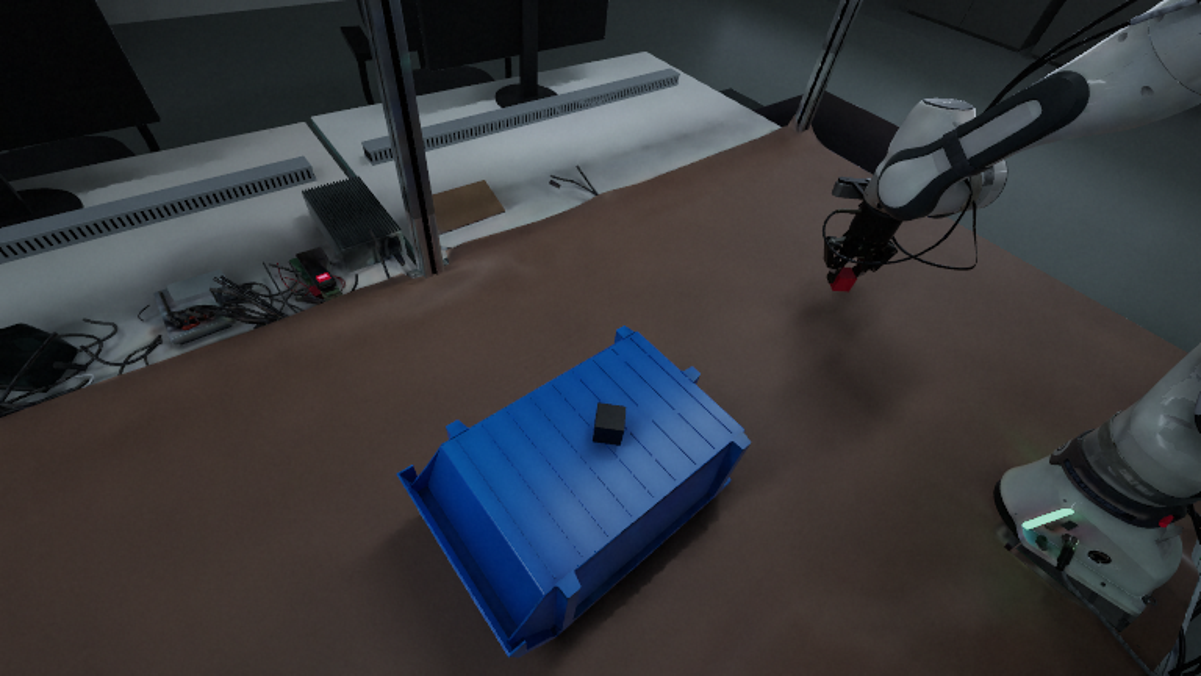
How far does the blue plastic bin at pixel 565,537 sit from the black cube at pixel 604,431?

roughly 12.6 centimeters

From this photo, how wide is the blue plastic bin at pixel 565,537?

27.3 centimeters

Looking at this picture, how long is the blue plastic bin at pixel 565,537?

It's about 38.9 centimeters long.

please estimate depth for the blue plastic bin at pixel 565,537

55.0 centimeters.

